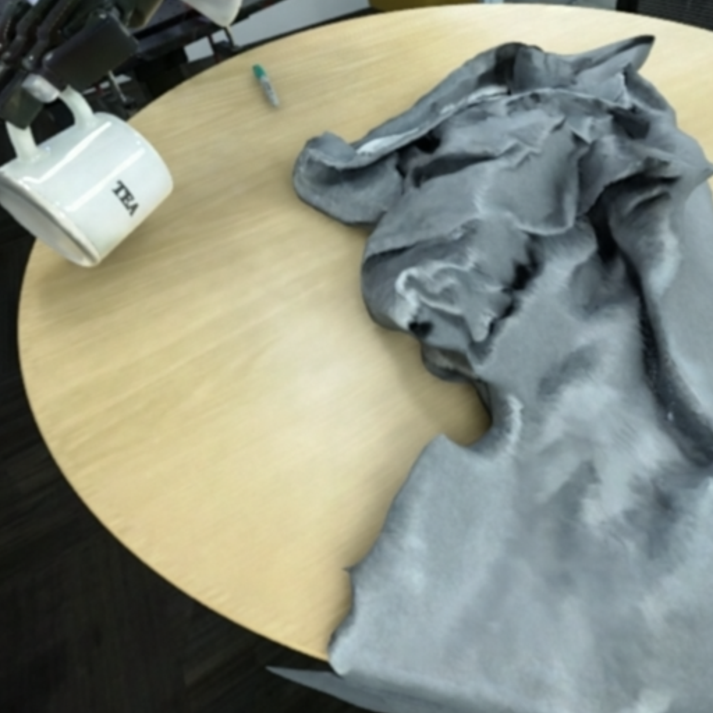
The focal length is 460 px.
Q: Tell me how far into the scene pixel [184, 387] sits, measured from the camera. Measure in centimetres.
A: 35.5 centimeters.
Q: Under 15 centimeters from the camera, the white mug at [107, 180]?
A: No.
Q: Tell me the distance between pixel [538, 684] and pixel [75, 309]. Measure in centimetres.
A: 42.3 centimeters.
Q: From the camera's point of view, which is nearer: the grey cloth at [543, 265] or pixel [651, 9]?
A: The grey cloth at [543, 265].
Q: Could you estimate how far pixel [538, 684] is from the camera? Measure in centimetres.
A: 23.1 centimeters.
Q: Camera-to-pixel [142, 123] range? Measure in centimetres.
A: 59.6 centimeters.
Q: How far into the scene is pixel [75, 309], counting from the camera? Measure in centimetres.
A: 41.5 centimeters.
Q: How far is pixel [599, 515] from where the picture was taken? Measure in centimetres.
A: 24.3 centimeters.
